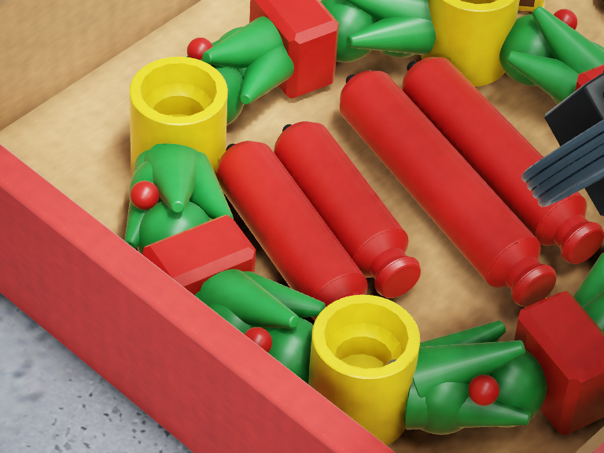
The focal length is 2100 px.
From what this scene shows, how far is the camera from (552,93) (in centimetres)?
54.1

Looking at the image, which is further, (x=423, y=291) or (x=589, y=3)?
(x=589, y=3)

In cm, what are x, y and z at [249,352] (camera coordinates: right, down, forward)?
(-1.1, 2.7, 44.4)

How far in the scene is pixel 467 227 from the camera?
1.668 feet

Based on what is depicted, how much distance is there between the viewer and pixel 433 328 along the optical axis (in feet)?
1.652

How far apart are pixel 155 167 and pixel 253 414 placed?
8.6 centimetres

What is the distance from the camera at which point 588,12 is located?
0.582m

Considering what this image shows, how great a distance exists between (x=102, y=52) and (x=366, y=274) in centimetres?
10.2

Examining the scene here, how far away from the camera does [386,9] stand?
0.548 m

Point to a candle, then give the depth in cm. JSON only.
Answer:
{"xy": [312, 255], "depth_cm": 49.7}

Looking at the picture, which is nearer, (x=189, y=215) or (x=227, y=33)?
(x=189, y=215)

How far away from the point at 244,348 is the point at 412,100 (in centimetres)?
12.1

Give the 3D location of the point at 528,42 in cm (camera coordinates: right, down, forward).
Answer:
(5.9, -4.8, 54.6)

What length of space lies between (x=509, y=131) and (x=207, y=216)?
3.20 inches

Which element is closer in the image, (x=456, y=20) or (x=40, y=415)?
(x=40, y=415)

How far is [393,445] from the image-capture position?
0.480 m

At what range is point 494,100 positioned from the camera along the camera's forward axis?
1.827ft

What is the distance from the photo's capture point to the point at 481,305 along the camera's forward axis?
509mm
